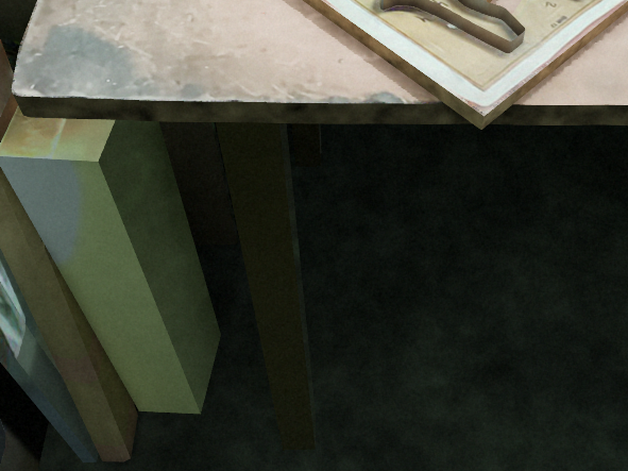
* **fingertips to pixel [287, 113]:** 0.428 m
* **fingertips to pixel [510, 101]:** 0.426 m
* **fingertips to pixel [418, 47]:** 0.444 m
